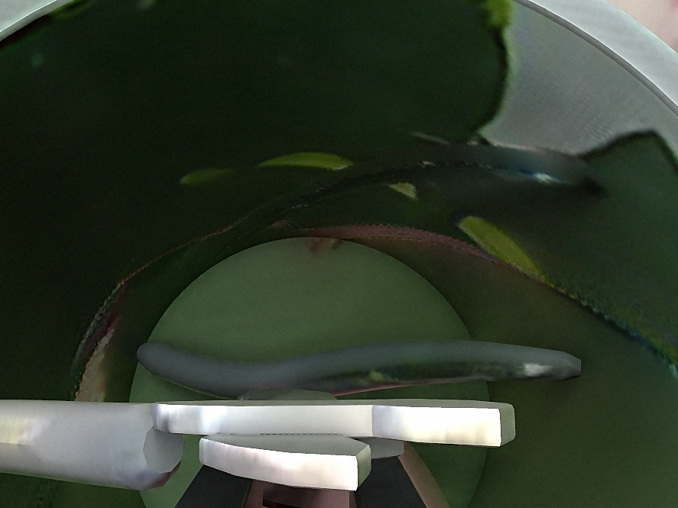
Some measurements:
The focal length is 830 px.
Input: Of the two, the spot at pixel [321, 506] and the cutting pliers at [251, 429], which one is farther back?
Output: the spot at pixel [321, 506]
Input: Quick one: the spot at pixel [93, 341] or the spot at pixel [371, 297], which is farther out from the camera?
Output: the spot at pixel [371, 297]
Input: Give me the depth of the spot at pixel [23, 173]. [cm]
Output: about 15.4 cm
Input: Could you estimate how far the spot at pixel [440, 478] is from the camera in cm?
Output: about 24.5 cm
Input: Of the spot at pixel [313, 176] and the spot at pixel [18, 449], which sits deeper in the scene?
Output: the spot at pixel [313, 176]
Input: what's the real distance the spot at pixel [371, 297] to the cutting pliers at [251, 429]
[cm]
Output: about 16.3 cm
